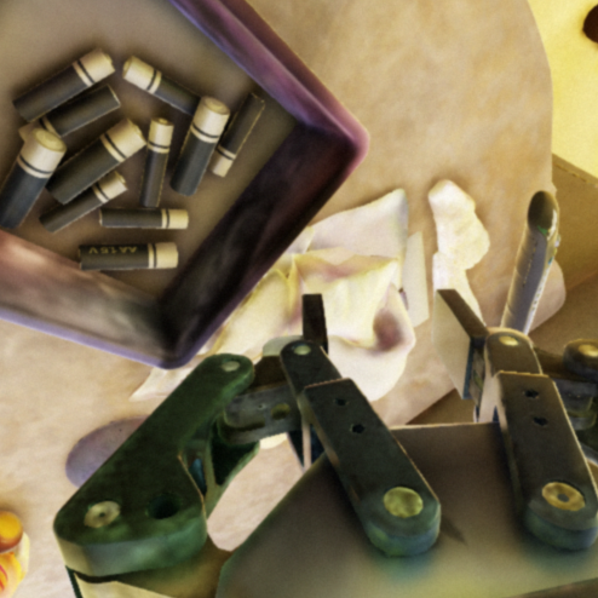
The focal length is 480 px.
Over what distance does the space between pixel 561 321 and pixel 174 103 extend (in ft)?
1.57

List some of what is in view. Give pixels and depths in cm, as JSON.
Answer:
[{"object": "crumpled cloth", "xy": [467, 241], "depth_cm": 36.6}, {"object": "small battery", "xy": [68, 211], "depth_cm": 23.9}]

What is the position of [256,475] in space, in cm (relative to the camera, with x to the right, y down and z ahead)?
(-4.2, 17.5, 47.5)

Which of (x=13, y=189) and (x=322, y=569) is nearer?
(x=322, y=569)

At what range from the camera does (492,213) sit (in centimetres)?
38.1

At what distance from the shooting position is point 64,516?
0.258 ft

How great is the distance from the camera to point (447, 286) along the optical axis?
15.79 inches

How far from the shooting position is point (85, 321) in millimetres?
247

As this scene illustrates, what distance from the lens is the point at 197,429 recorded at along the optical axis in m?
0.10

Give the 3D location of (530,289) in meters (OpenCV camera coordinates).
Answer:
(0.181, -0.007, 0.368)

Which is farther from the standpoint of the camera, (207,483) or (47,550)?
(47,550)

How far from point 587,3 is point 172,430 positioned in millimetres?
1243

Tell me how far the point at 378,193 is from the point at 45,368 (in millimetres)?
243

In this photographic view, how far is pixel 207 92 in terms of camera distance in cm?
23.9

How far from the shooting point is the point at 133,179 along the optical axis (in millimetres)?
251

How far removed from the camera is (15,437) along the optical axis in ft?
1.08

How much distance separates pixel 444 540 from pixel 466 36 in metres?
0.29

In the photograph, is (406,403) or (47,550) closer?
(47,550)
